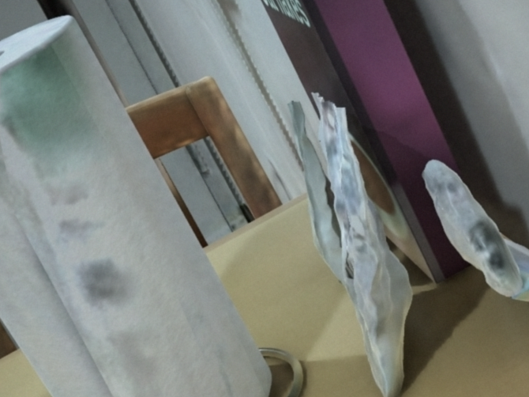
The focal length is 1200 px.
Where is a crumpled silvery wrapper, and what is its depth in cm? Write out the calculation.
Position in the image: (384, 299)
Endpoints: (318, 93), (402, 364)
Span in pixels = √((402 − 318)² + (364 − 93)²) = 284 px
Actual span ≈ 18.5 cm
Distance from the camera = focal length × actual span / span in pixels = 1200 × 18.5 / 284 = 78.2 cm
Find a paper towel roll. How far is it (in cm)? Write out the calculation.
Position in the image: (178, 380)
Endpoints: (0, 317), (183, 214)
Span in pixels = √((183 − 0)² + (317 − 214)²) = 210 px
Actual span ≈ 13.2 cm
Distance from the camera = focal length × actual span / span in pixels = 1200 × 13.2 / 210 = 75.4 cm
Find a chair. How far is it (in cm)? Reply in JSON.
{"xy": [186, 107], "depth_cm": 132.9}
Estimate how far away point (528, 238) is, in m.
0.898
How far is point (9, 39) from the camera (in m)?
0.784
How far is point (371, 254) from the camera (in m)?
0.731
